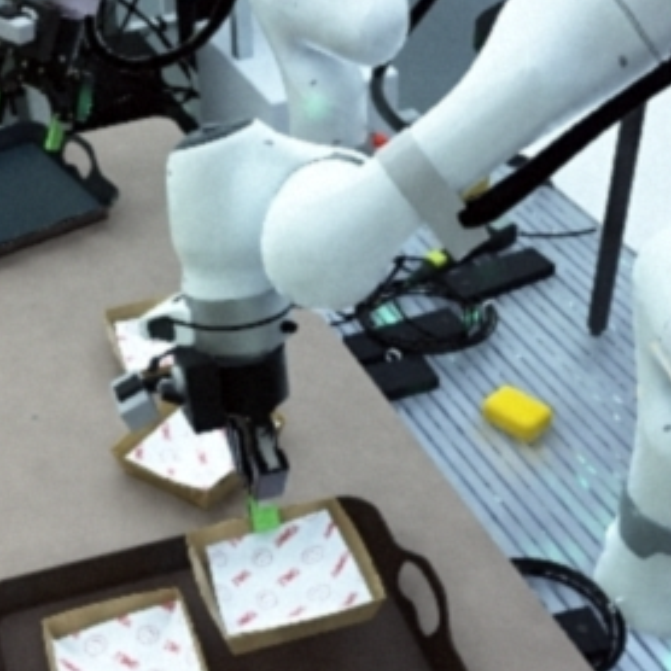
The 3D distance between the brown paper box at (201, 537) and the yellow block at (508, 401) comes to 0.56 m.
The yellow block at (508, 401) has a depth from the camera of 1.57 m.
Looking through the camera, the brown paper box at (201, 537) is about 1.13 m away.
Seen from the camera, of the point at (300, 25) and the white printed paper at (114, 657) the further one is the point at (300, 25).
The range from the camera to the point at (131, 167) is 1.84 m.
